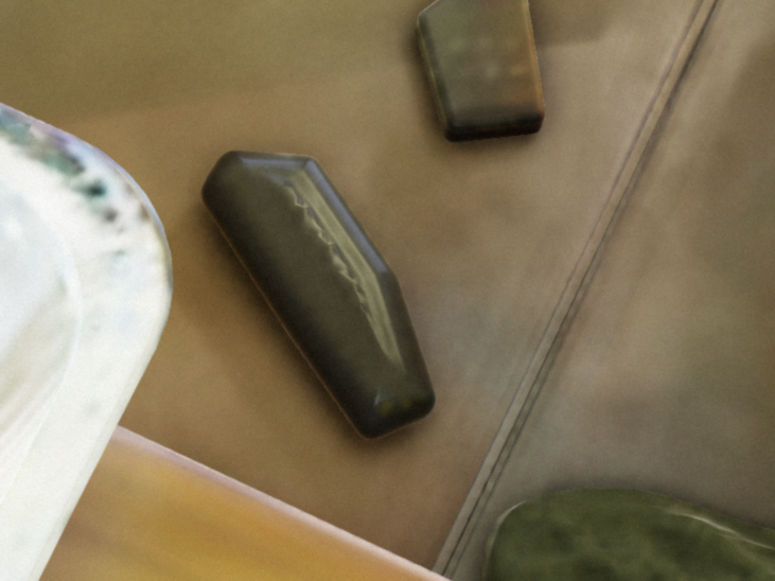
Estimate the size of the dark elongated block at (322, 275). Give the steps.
Actual span ≈ 14.6 cm
Edge pixels: (236, 149), (420, 419)
Span in pixels = √((420 - 236)² + (419 - 149)²) = 327 px
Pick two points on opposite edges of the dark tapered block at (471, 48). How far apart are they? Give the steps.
Actual span ≈ 5.2 cm
Edge pixels: (422, 56), (533, 39)
Span in pixels = √((533 - 422)² + (56 - 39)²) = 112 px
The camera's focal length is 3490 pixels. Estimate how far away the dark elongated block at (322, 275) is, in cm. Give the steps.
Distance = focal length × actual span / span in pixels = 3490 × 14.6 / 327 = 155.8 cm
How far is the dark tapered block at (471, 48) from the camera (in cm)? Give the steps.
Distance = focal length × actual span / span in pixels = 3490 × 5.2 / 112 = 162.0 cm
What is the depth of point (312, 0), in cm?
162.0
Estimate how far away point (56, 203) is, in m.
0.794
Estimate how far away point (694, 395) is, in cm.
156.0
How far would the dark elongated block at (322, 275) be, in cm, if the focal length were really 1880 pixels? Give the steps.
Distance = focal length × actual span / span in pixels = 1880 × 14.6 / 327 = 83.9 cm
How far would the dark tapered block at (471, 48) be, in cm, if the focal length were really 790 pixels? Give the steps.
Distance = focal length × actual span / span in pixels = 790 × 5.2 / 112 = 36.7 cm
